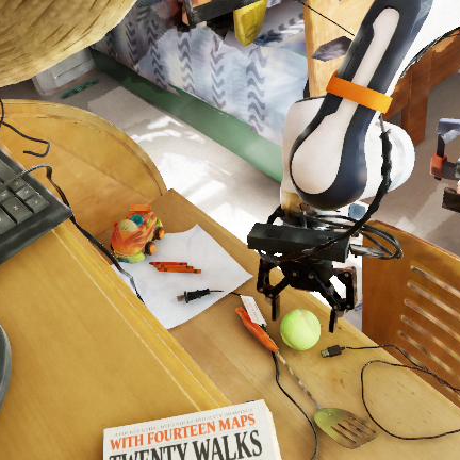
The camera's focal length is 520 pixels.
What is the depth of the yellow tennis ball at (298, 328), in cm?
78.0
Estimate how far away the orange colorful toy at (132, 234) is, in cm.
106.7
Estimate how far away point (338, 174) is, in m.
0.575
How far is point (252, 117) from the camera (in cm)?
208.9
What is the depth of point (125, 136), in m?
1.059
